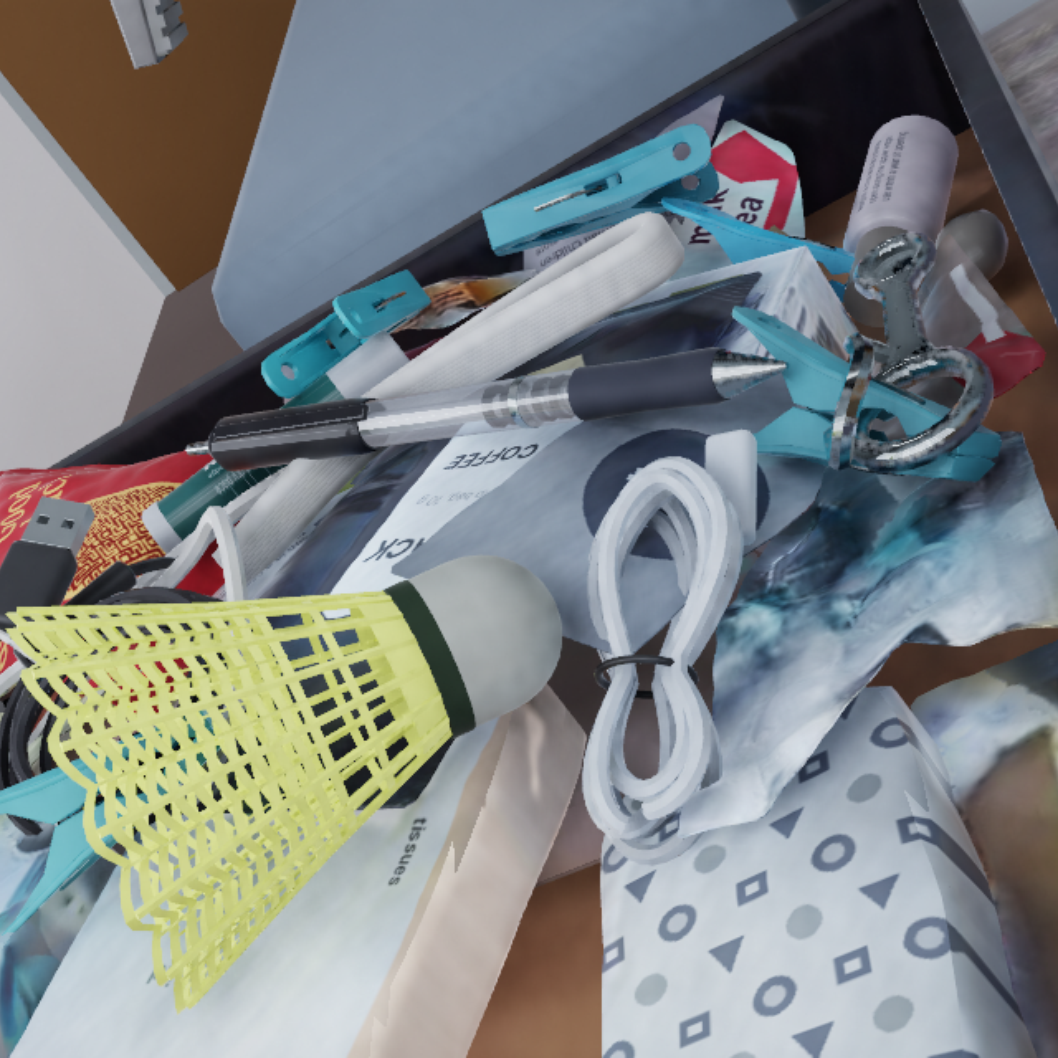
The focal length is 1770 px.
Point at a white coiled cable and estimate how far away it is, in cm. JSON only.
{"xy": [691, 759], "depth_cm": 25.7}
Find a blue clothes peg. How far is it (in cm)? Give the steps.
Pixel: (538, 210)
Endpoints: (484, 220), (709, 159)
Size in the image = √((709 − 484)² + (220 − 159)²) = 233 px
Physical size ≈ 5.5 cm
Depth = focal length × physical size ÷ size in the image = 1770 × 5.5 ÷ 233 = 41.8 cm
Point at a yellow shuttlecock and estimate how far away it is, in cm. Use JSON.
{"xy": [493, 624], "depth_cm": 27.2}
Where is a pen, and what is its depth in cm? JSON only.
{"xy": [509, 402], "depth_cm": 33.5}
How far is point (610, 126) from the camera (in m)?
1.665
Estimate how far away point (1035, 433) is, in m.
0.337
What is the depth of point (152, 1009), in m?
0.291
